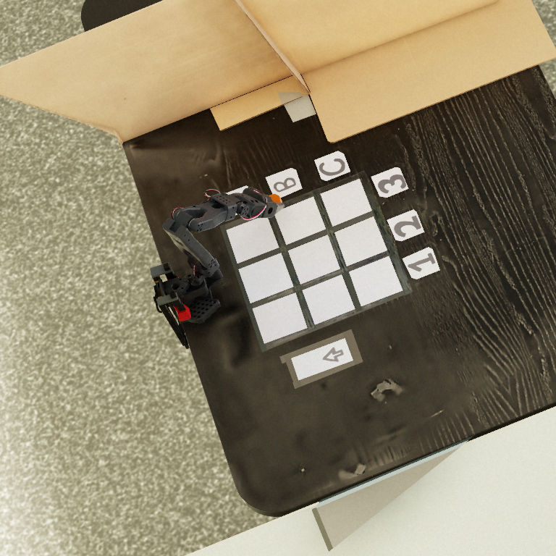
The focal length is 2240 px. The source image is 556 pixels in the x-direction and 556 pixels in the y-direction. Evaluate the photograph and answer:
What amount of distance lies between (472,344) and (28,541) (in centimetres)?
137.5

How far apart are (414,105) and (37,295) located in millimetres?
1320

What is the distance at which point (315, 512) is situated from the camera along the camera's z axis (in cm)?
415.8

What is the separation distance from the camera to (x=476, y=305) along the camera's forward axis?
4.297 meters

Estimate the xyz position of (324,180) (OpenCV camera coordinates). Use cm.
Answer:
(9.5, -19.7, 453.6)

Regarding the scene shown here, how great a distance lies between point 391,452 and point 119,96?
0.973 m

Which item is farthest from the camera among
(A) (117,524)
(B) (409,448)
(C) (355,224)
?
(A) (117,524)

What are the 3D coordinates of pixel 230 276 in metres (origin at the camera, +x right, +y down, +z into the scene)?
(-0.095, -0.004, 4.476)

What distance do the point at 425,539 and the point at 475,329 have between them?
0.439 meters

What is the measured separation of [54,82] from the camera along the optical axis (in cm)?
450.9

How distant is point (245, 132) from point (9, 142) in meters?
1.263

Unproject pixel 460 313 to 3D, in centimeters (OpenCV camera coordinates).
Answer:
(34.9, 6.9, 429.7)

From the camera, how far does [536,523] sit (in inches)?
158.87

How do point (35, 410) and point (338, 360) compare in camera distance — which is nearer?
point (338, 360)

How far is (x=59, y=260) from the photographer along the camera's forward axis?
5517 millimetres

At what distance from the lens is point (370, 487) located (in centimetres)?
415.6

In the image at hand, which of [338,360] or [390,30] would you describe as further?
[390,30]

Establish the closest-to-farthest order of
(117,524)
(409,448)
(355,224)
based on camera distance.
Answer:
(409,448), (355,224), (117,524)

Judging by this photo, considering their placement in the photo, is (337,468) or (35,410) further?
(35,410)

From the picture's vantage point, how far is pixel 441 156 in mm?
4493

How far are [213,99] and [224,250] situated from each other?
0.363 m

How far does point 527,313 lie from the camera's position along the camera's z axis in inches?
167.70

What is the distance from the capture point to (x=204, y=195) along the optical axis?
15.070 ft
